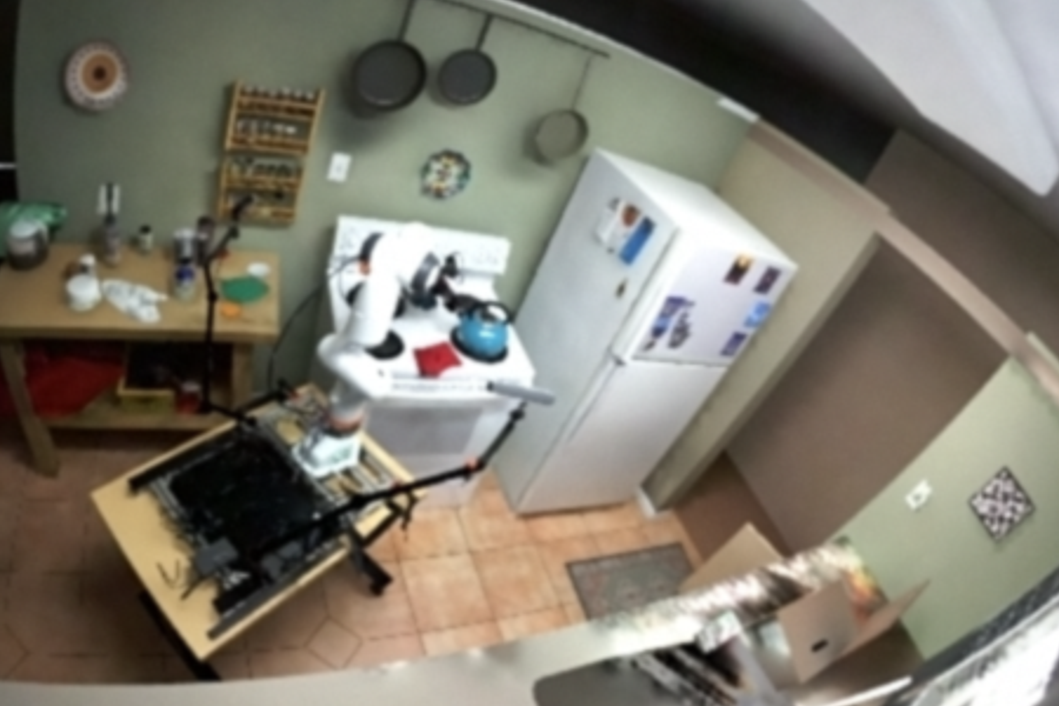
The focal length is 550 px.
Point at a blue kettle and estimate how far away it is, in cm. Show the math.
Location: (476, 337)
Endpoints: (459, 330), (505, 325)
Span in pixels = √((505 − 459)² + (330 − 325)²) = 46 px
True span ≈ 17.8 cm
Distance from the camera = focal length × true span ÷ span in pixels = 550 × 17.8 ÷ 46 = 212.8 cm
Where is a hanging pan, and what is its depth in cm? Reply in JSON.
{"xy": [380, 76], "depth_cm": 169.1}
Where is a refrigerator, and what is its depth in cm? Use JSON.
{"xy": [598, 450], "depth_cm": 253.5}
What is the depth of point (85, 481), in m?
1.848
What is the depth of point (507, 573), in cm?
251.4
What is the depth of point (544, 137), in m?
2.126
